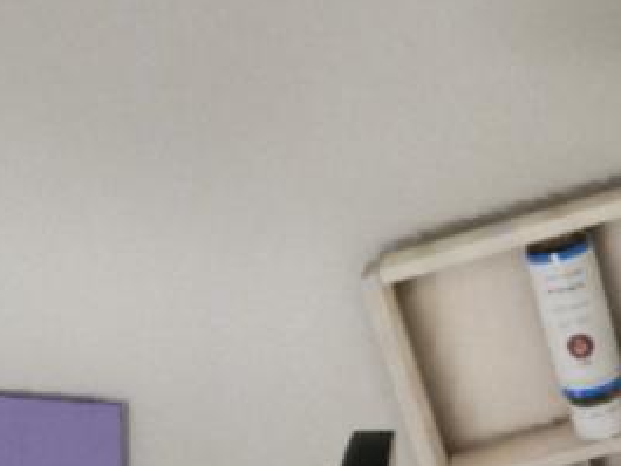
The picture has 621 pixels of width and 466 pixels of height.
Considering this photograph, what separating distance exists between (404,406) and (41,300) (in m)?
0.142

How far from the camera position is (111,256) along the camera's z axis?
0.366 meters

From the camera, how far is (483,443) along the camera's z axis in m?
0.362

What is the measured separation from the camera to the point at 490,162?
1.117ft

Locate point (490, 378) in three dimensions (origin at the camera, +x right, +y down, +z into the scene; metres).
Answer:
(0.070, 0.056, 0.356)

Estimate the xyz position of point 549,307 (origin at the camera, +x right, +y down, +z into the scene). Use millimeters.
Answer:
(85, 27, 326)

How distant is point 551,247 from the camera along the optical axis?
319 mm

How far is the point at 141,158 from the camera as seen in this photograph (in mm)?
357

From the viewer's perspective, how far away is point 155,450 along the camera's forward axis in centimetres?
38.1

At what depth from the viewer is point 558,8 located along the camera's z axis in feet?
1.070

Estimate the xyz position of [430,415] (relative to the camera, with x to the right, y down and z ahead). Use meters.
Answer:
(0.045, 0.070, 0.352)

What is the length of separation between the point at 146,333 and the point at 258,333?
4.2cm

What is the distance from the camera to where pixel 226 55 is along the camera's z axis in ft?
1.131

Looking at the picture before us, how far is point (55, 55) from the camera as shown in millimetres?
353
